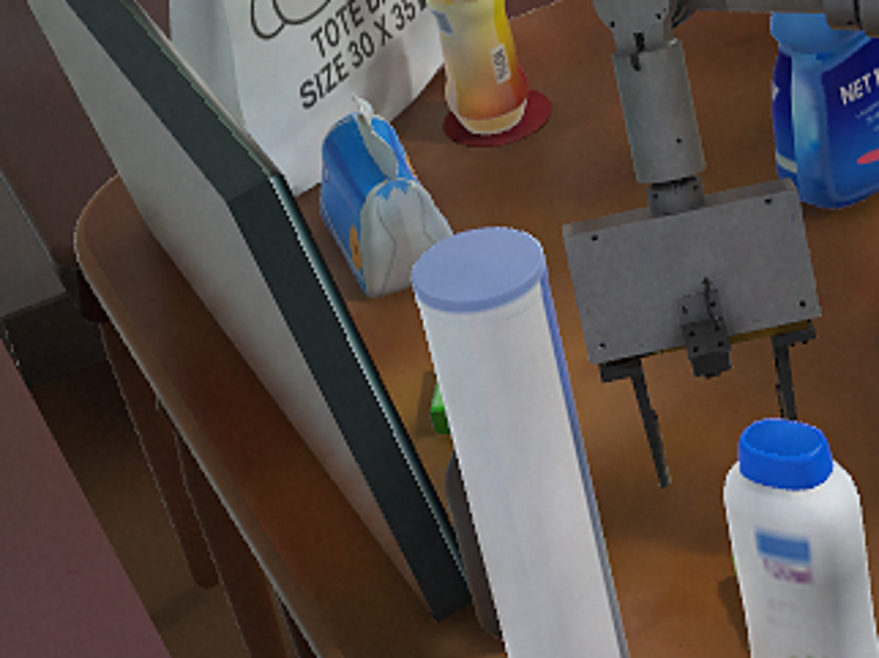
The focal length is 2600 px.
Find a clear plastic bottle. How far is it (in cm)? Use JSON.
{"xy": [490, 99], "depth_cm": 215.3}
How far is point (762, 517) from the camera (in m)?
1.469
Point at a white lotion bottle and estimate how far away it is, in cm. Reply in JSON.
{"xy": [793, 612], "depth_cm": 150.2}
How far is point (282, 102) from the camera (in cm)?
211.2
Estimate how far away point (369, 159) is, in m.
2.018
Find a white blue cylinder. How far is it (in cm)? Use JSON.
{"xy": [566, 656], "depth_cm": 140.5}
